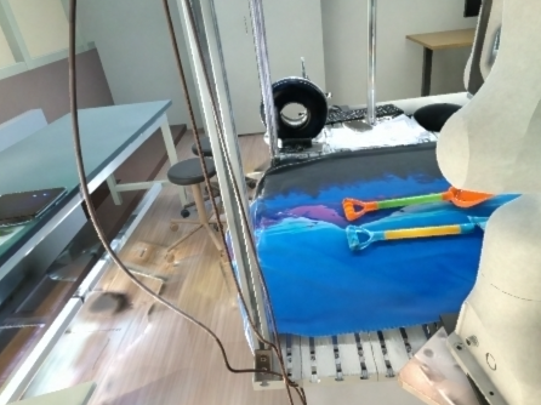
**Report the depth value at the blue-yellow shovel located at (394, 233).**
approx. 87.9 cm

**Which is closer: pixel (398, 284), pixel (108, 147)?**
pixel (398, 284)

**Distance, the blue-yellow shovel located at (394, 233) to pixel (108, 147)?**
approx. 135.2 cm

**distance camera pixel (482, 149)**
approx. 40.4 cm

